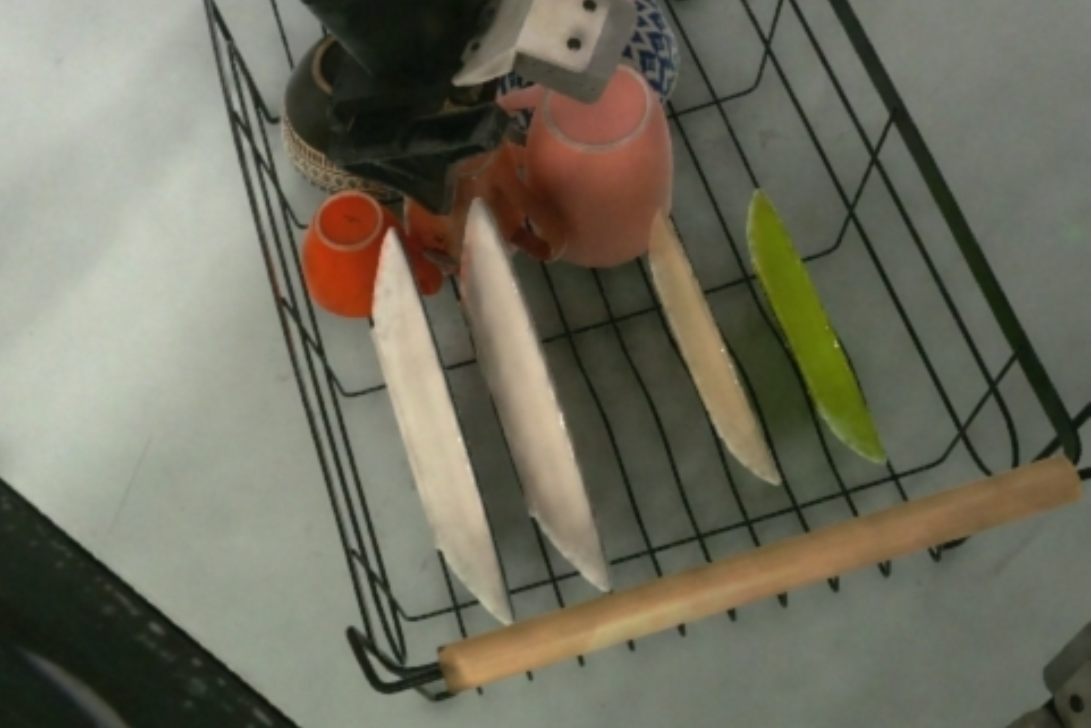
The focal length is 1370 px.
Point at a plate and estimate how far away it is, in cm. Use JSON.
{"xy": [416, 420], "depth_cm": 59.6}
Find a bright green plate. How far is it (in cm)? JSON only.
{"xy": [822, 377], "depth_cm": 63.8}
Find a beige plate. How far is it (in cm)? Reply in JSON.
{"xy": [695, 325], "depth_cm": 63.4}
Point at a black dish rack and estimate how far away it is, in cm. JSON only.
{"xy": [881, 543], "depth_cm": 51.5}
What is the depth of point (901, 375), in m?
0.754
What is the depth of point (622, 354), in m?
0.782
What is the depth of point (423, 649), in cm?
72.6
